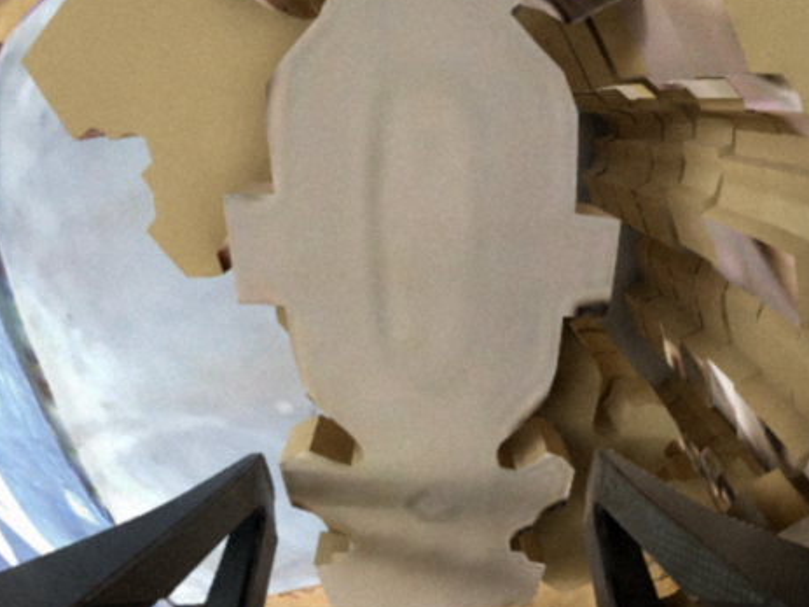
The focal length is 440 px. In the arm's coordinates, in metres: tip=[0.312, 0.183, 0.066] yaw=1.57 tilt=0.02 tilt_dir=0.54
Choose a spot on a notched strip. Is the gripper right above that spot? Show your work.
Notched strip: pixel (633, 181)
Going straight down, the gripper lands at: (426, 458)
Gap right in the image ≈ 0.055 m
Gap up in the image ≈ 0.062 m
Image right, in the arm's axes = (cos(yaw), sin(yaw)) = (cos(1.57), sin(1.57)) = (0.001, 1.000)
Image up, in the arm's axes = (-sin(yaw), cos(yaw)) = (-1.000, 0.001)
Move = gap right * image right + gap up * image up = 0.055 * (0.001, 1.000) + 0.062 * (-1.000, 0.001) = (-0.062, 0.055) m
Target = tip + move = (0.312, 0.183) + (-0.062, 0.055) = (0.250, 0.238) m
Length of the move = sqrt((-0.062)^2 + 0.055^2) = 0.083 m
Lined up (within 0.02 m)? 0.083 >= 0.02, so no
